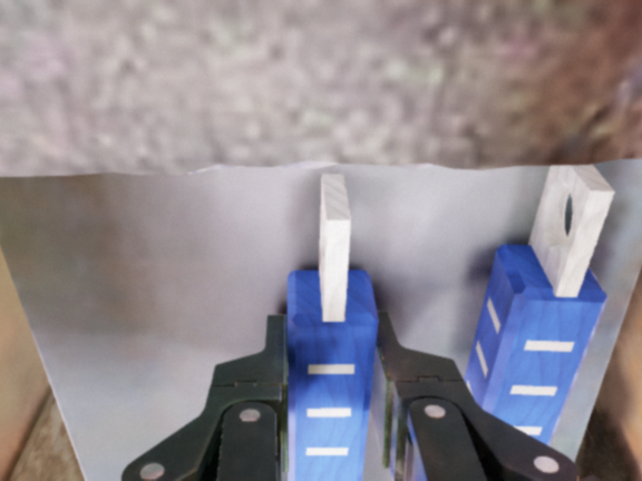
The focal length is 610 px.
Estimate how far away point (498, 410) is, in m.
0.156
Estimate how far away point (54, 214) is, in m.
0.152
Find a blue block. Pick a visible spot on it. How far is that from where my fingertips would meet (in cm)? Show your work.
Where the fingertips would meet: pixel (325, 344), depth ≈ 16.7 cm
Blue block: pixel (548, 276), depth ≈ 13.9 cm
Ahead = object depth − fingertip depth = 13.9 − 16.7 = -2.8 cm
Right of the fingertips ≈ 4.9 cm
Down from the fingertips ≈ -2.0 cm
Total distance = √(ahead² + right² + down²) = √((-2.8)² + 4.9² + (-2.0)²) = 6.0 cm
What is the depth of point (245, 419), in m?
0.116
